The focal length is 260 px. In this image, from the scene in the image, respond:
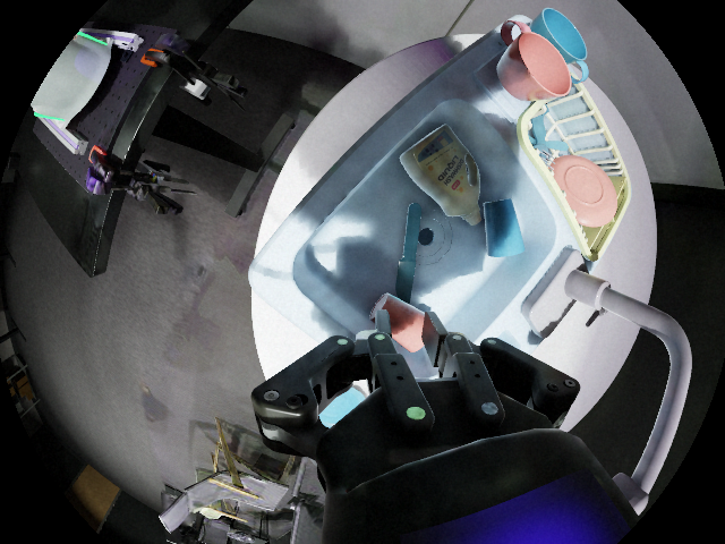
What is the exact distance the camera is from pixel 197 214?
3.977ft

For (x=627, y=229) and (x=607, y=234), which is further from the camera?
(x=627, y=229)

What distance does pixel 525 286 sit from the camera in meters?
0.20

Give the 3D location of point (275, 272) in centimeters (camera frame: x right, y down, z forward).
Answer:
(-6.3, 0.0, 17.8)

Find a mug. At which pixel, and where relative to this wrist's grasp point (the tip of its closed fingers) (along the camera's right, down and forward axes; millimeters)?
(532, 79), offset (91, -170, -55)

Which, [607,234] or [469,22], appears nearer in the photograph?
[607,234]

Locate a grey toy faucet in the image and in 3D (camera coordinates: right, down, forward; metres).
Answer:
(578, 285), at (0.192, 0.012, 0.171)

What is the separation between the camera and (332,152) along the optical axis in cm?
25.3

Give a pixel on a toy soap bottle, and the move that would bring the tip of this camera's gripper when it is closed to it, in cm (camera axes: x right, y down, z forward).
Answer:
[421,160], offset (2.2, -12.8, 2.7)

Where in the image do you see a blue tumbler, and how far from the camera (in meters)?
(510, 244), 0.214 meters

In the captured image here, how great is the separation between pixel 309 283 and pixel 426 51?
307 millimetres

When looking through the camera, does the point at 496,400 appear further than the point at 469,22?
No

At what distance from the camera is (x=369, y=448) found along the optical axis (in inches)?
2.40

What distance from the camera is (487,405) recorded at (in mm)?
69

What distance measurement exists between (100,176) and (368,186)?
1.263 ft

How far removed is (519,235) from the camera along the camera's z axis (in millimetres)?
215

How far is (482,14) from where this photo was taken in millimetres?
431

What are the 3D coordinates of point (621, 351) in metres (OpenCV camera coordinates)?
(0.671, 0.207, 0.397)

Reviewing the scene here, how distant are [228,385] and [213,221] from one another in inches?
43.80

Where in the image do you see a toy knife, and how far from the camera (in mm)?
[408,253], 244 mm

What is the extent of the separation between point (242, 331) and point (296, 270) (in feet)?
4.70

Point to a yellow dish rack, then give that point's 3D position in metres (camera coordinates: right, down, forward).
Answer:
[598, 244], at (0.267, -0.031, 0.202)

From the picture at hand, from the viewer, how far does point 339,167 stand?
0.537 ft
